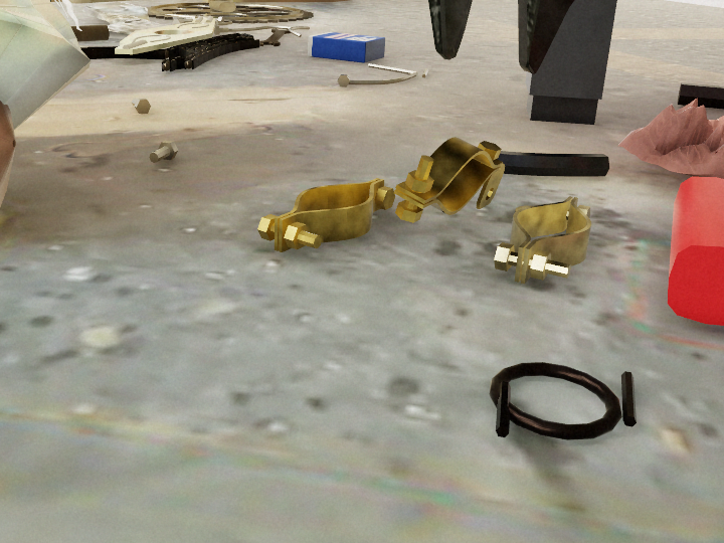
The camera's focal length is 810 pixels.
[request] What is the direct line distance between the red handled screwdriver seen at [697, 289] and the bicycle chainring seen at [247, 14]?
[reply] 82.4 centimetres
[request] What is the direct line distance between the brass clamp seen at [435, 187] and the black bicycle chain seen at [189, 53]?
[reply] 40.9 centimetres
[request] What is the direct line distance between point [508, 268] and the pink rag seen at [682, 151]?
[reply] 14.4 centimetres
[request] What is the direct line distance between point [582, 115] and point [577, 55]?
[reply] 3.6 centimetres
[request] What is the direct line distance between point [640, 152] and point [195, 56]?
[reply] 36.8 centimetres
